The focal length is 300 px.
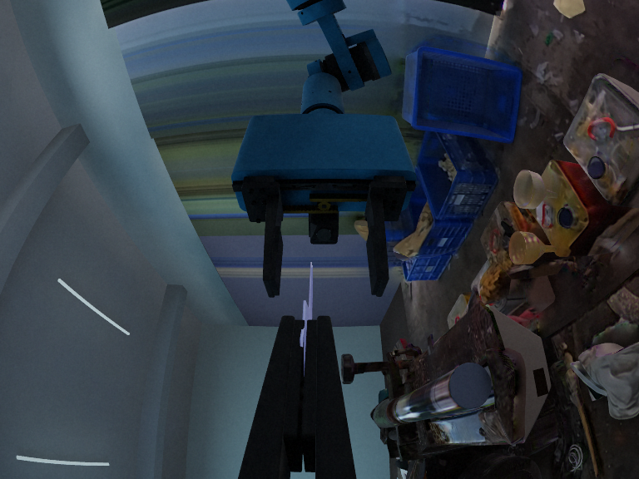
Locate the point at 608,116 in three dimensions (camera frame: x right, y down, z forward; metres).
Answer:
(0.680, -0.289, 0.413)

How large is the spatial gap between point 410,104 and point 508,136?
22.29 inches

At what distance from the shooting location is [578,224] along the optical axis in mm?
572

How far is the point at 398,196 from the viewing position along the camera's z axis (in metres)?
0.212

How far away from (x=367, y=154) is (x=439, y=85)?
167.2 centimetres

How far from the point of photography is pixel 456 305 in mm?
1376

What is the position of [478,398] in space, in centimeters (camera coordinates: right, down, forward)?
(11.6, 11.6, 17.3)

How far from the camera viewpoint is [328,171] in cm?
21.1

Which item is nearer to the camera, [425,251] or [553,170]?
[553,170]

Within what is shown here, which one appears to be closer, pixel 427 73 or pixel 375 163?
pixel 375 163

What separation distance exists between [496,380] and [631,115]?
67.8cm

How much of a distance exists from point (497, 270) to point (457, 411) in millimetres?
951

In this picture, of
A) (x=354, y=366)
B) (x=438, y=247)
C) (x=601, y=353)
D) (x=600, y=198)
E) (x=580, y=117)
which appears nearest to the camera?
(x=601, y=353)

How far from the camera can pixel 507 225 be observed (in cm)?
91.2

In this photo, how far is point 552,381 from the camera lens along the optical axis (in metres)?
0.296

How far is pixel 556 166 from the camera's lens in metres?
0.647

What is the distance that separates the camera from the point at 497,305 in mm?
1035
